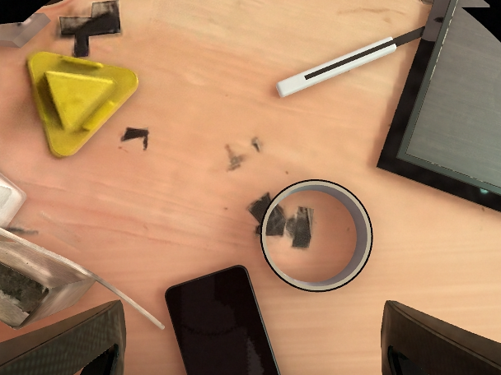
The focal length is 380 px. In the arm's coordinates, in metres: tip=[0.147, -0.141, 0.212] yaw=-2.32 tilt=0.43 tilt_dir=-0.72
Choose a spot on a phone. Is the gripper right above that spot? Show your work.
Phone: at (227, 323)
Where the gripper would land: (253, 270)
Offset right in the picture ≈ -0.021 m
Offset up in the picture ≈ -0.041 m
Picture right, in the arm's axes = (cos(yaw), sin(yaw)) = (cos(-2.32), sin(-2.32)) = (-0.681, -0.732)
Picture up, in the arm's axes = (-sin(yaw), cos(yaw)) = (0.732, -0.681)
Move = offset right × picture right + offset up × picture up = -0.021 × (-0.681, -0.732) + (-0.041) × (0.732, -0.681) = (-0.016, 0.043) m
Target = tip + move = (0.147, -0.141) + (-0.016, 0.043) = (0.131, -0.098) m
Length of the move = √((-0.016)² + 0.043²) = 0.046 m
Lined up (within 0.02 m)? 0.046 ≥ 0.02, so no
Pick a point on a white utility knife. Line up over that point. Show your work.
White utility knife: at (292, 83)
Where the gripper would land: (253, 270)
Offset right in the picture ≈ 0.033 m
Offset up in the picture ≈ 0.158 m
Picture right, in the arm's axes = (cos(yaw), sin(yaw)) = (cos(-2.32), sin(-2.32)) = (-0.681, -0.732)
Picture up, in the arm's axes = (-sin(yaw), cos(yaw)) = (0.732, -0.681)
Move = offset right × picture right + offset up × picture up = 0.033 × (-0.681, -0.732) + 0.158 × (0.732, -0.681) = (0.093, -0.132) m
Target = tip + move = (0.147, -0.141) + (0.093, -0.132) = (0.240, -0.273) m
Length of the move = √(0.093² + (-0.132)²) = 0.161 m
Lined up to begin with (within 0.02 m)? 0.161 ≥ 0.02, so no
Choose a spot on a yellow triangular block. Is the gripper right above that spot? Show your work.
Yellow triangular block: at (63, 89)
Where the gripper would land: (253, 270)
Offset right in the picture ≈ -0.156 m
Offset up in the picture ≈ 0.147 m
Picture right, in the arm's axes = (cos(yaw), sin(yaw)) = (cos(-2.32), sin(-2.32)) = (-0.681, -0.732)
Picture up, in the arm's axes = (-sin(yaw), cos(yaw)) = (0.732, -0.681)
Move = offset right × picture right + offset up × picture up = -0.156 × (-0.681, -0.732) + 0.147 × (0.732, -0.681) = (0.214, 0.014) m
Target = tip + move = (0.147, -0.141) + (0.214, 0.014) = (0.361, -0.127) m
Length of the move = √(0.214² + 0.014²) = 0.214 m
Lined up (within 0.02 m)? 0.214 ≥ 0.02, so no
